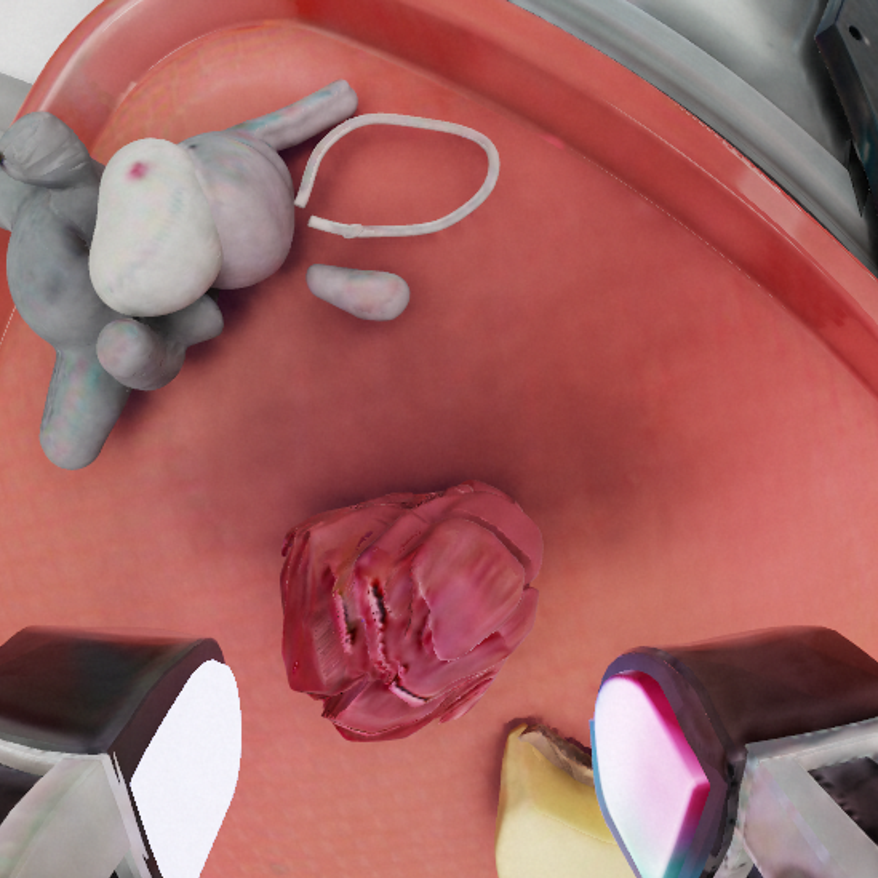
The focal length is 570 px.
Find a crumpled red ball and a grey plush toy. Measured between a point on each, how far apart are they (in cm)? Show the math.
Crumpled red ball: at (400, 576), depth ≈ 8.4 cm
Grey plush toy: at (152, 239), depth ≈ 7.0 cm
Offset across the image ≈ 6.0 cm
Depth offset = 8.4 − 7.0 = 1.4 cm
Total distance = √(offset across the image² + depth offset²) = √(6.0² + 1.4²) = 6.2 cm
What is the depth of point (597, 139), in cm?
10.2
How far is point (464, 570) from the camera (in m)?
0.082
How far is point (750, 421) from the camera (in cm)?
11.8
